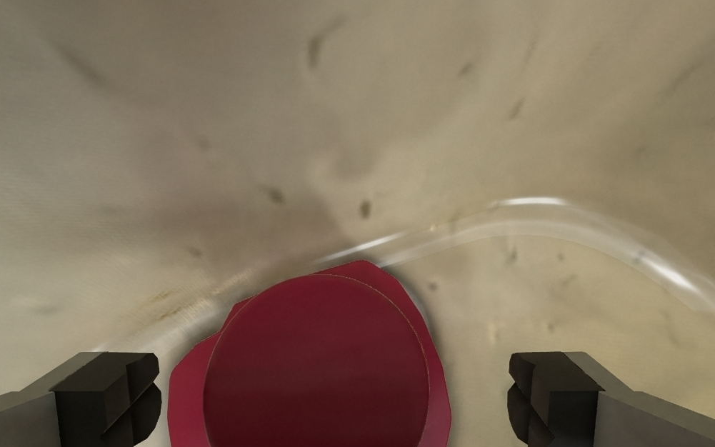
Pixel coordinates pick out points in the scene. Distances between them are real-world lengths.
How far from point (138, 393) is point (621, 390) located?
9.1cm

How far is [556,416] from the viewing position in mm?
66

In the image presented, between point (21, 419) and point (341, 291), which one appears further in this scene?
point (341, 291)

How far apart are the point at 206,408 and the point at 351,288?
0.125ft

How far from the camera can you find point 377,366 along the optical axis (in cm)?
8.1

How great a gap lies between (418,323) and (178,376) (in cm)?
10.9

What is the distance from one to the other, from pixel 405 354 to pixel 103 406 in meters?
0.057

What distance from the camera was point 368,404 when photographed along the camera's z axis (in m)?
0.078

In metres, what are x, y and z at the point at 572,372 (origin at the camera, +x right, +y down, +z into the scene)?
(0.040, 0.028, 0.071)

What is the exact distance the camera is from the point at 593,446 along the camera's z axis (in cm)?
6.6

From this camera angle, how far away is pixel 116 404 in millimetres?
69

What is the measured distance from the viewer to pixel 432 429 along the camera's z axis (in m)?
0.161

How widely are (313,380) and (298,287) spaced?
2.0 centimetres

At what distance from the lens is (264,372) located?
0.262ft

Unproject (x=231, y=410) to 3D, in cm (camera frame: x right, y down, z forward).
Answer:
(-2.5, 3.8, 7.7)

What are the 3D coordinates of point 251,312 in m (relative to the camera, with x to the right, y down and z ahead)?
(-0.024, 0.020, 0.084)

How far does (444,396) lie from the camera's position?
0.166 m

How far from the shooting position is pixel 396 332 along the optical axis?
84 millimetres
